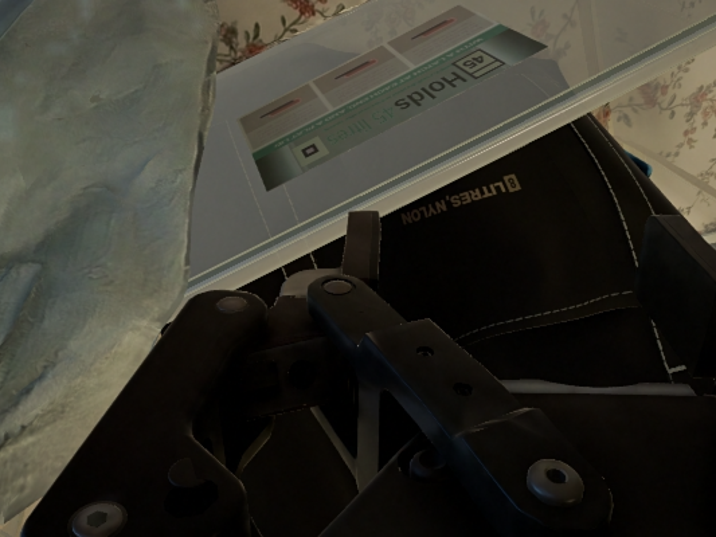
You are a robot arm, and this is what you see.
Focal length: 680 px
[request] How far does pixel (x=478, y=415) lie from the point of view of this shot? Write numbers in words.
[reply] Eight centimetres.
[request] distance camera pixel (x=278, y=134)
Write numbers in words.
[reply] Thirty-seven centimetres.
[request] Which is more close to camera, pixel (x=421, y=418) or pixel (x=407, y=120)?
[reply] Pixel (x=421, y=418).
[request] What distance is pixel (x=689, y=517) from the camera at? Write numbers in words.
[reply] Eight centimetres.
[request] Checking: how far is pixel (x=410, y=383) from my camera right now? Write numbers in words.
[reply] Nine centimetres.
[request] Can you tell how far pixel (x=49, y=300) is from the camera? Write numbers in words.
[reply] Twenty-five centimetres.
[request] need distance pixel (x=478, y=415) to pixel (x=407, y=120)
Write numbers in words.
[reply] Twenty-six centimetres.
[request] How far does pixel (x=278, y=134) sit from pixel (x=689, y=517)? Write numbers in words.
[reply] Thirty-two centimetres.
